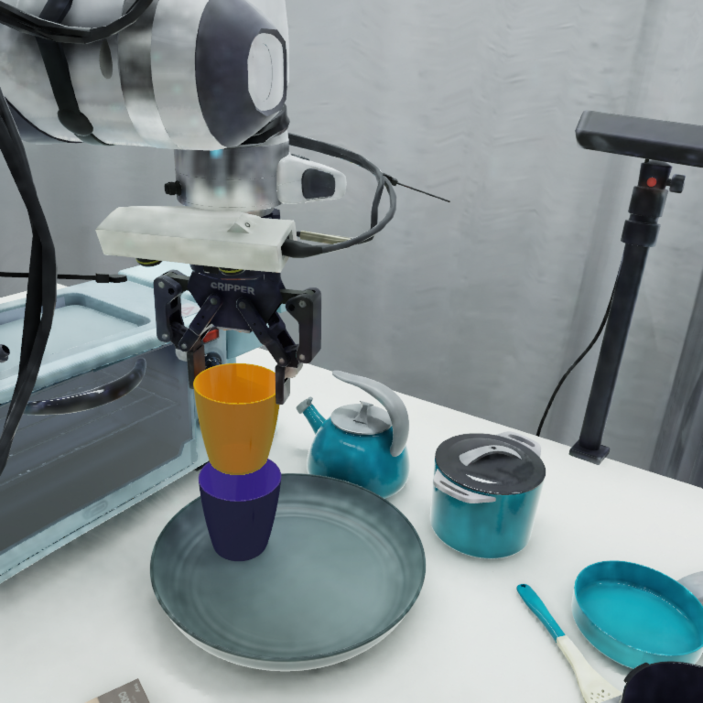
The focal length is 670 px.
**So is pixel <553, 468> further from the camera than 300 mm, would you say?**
Yes.

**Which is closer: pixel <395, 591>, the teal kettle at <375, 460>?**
Pixel <395, 591>.

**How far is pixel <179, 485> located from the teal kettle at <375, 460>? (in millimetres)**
Approx. 227 mm.

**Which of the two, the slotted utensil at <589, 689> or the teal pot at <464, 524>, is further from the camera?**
The teal pot.

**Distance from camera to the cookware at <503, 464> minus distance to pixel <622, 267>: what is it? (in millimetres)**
Approx. -127 mm.

